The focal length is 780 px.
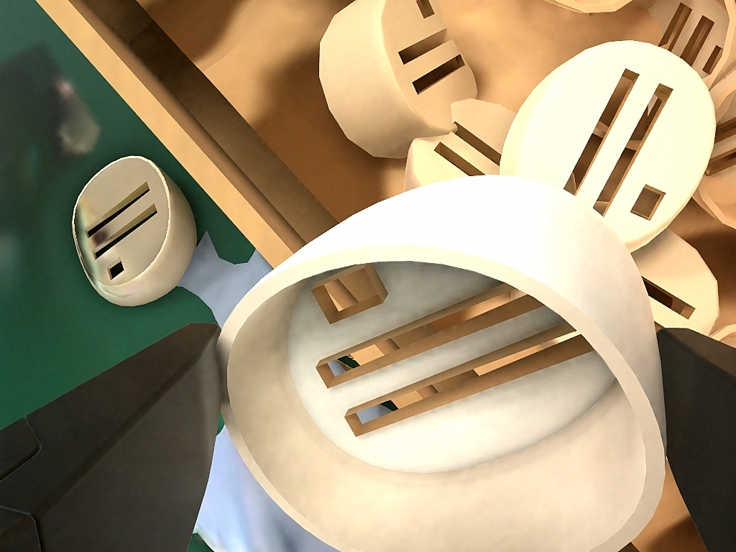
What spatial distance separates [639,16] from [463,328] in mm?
188

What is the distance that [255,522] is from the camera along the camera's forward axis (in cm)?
32.6

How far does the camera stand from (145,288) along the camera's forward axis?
343mm

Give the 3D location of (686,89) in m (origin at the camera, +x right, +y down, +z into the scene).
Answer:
(0.082, -0.048, 0.202)

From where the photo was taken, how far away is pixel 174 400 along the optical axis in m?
0.085

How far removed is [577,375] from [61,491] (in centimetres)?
7.8

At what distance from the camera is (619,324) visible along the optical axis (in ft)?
0.283

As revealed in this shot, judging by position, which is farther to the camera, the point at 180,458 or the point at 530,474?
the point at 530,474

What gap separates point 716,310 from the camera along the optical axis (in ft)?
0.754

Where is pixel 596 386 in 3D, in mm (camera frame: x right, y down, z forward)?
(34, 17, 117)

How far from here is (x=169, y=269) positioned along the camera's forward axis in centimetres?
34.1

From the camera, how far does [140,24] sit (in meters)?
0.317

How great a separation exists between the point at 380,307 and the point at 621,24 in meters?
0.185

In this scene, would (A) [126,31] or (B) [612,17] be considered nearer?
(B) [612,17]

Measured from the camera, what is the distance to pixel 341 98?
24.0cm

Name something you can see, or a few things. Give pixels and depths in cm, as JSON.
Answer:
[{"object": "slotted plastic container", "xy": [533, 417], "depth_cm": 12.0}, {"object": "cream slotted container", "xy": [157, 269], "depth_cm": 33.7}]

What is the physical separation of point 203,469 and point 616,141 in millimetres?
154
